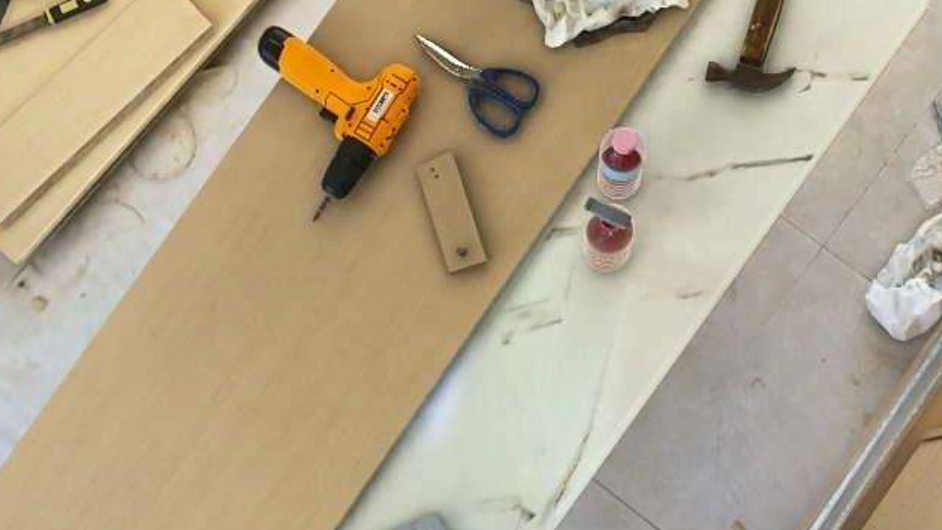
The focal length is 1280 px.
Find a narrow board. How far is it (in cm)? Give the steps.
Pixel: (174, 21)
Edges: (58, 75), (107, 127)
Span in the image = √((107 - 58)² + (127 - 75)²) = 71 px
Real span ≈ 13.8 cm
Depth = focal length × real span / span in the image = 1280 × 13.8 / 71 = 248.8 cm
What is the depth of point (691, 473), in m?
2.335
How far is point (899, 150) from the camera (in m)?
2.394
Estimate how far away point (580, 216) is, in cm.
163.8
